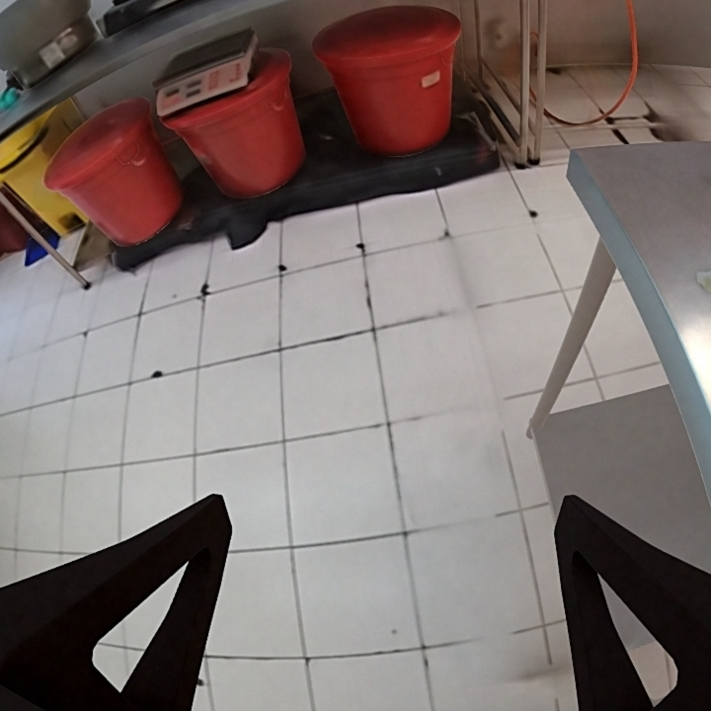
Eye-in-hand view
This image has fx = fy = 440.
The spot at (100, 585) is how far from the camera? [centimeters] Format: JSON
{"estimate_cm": 6.0}
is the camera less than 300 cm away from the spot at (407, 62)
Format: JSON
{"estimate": true}
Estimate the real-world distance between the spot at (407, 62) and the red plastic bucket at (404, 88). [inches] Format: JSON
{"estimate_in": 4.0}
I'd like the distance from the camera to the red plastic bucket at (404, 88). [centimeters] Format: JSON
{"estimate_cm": 122.0}
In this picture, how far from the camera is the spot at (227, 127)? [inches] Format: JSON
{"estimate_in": 49.4}
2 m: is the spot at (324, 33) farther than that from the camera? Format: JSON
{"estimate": false}
